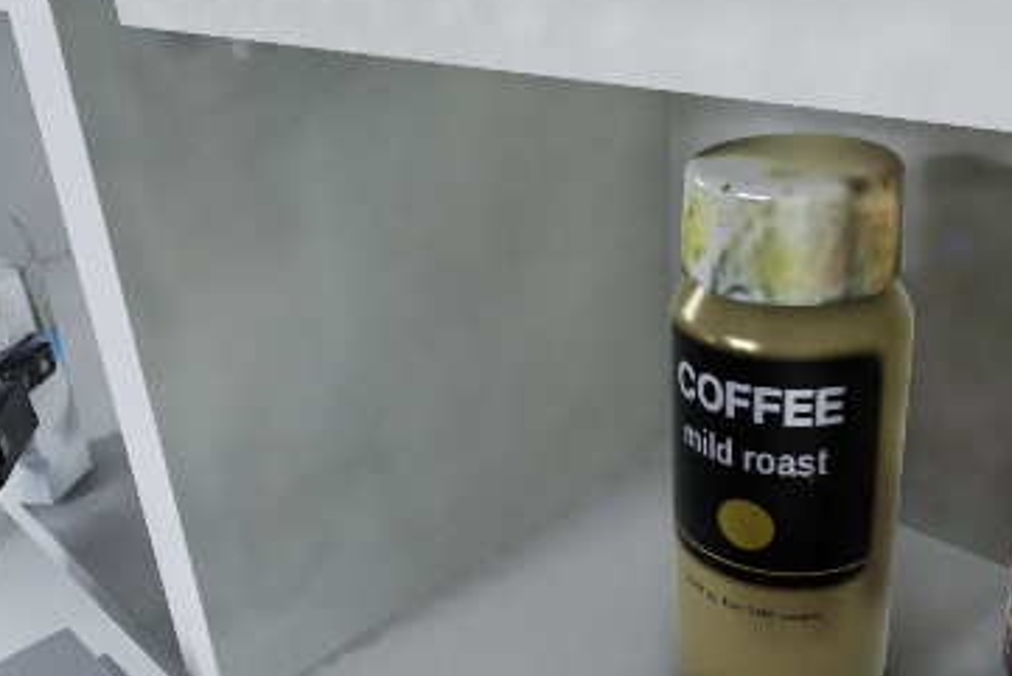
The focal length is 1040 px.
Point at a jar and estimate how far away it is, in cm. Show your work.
Location: (761, 635)
Opposite edges: (673, 496), (899, 502)
Size in pixels = sqrt((899 - 673)**2 + (502 - 496)**2) = 226 px
Physical size ~ 7.2 cm
Distance = focal length * physical size / size in pixels = 1040 * 7.2 / 226 = 33.1 cm
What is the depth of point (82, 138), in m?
0.29
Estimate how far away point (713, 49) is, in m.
0.15
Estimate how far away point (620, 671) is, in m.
0.39
